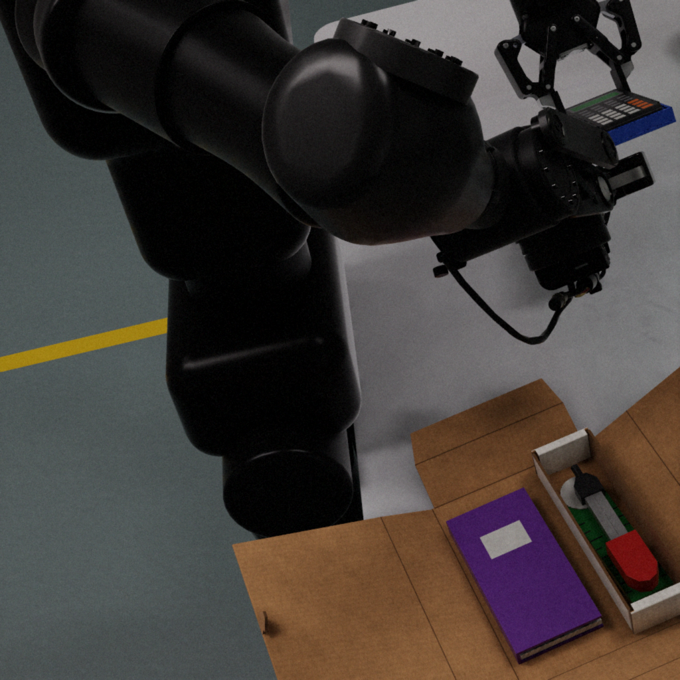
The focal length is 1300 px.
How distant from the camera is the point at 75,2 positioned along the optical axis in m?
0.759

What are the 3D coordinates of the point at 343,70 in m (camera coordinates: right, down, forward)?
(0.002, -0.128, 0.616)

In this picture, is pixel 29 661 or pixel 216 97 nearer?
pixel 216 97

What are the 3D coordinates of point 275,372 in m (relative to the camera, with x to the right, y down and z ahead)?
(-0.058, 0.029, 1.182)

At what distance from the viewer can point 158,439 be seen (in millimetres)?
2412

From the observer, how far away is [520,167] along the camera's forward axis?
0.743 meters

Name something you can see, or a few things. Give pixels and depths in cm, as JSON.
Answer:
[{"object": "slide cover", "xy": [667, 111], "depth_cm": 118.6}, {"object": "drawing compass", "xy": [611, 528], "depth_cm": 109.9}, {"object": "notebook", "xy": [512, 524], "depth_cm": 113.1}, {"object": "point guard", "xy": [628, 545], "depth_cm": 107.8}]

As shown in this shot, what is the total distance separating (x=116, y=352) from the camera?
2613 millimetres

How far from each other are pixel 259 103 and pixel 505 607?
1.865ft

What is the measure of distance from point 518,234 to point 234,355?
1.551 ft

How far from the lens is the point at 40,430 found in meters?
2.507

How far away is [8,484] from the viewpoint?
2424 millimetres

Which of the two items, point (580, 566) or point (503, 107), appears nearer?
point (580, 566)

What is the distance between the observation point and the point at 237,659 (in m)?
2.030

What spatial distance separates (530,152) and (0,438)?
6.420 ft

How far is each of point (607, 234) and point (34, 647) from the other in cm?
157.4

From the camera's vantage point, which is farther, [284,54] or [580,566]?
[580,566]

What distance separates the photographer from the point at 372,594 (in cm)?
109.4
